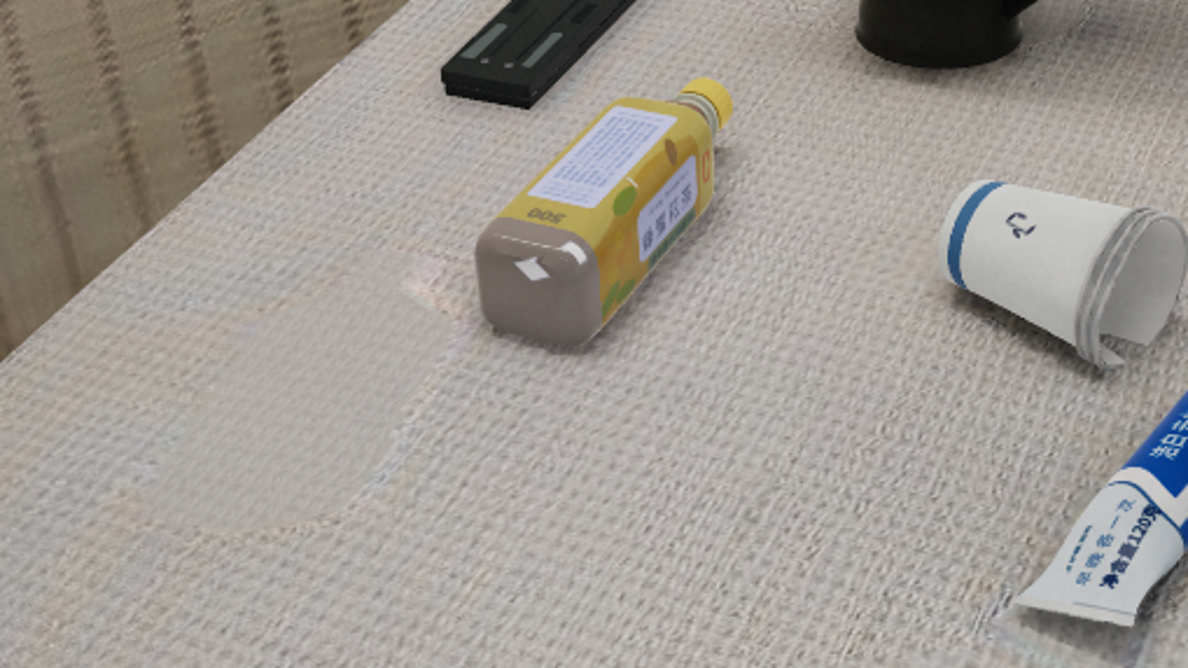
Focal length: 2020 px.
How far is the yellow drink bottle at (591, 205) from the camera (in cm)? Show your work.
True size ≈ 7.5 cm
Edge pixels: (549, 163), (654, 268)
Apparent size = sqrt((654 - 549)^2 + (268 - 163)^2) = 148 px
Depth = focal length * true size / apparent size = 2020 * 7.5 / 148 = 102.4 cm
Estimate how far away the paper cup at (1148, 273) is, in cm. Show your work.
True size ≈ 7.7 cm
Edge pixels: (1101, 368), (1176, 217)
Apparent size = sqrt((1176 - 1101)^2 + (368 - 217)^2) = 169 px
Depth = focal length * true size / apparent size = 2020 * 7.7 / 169 = 92.0 cm
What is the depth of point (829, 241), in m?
1.05
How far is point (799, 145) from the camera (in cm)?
113.0
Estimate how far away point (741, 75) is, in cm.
119.5
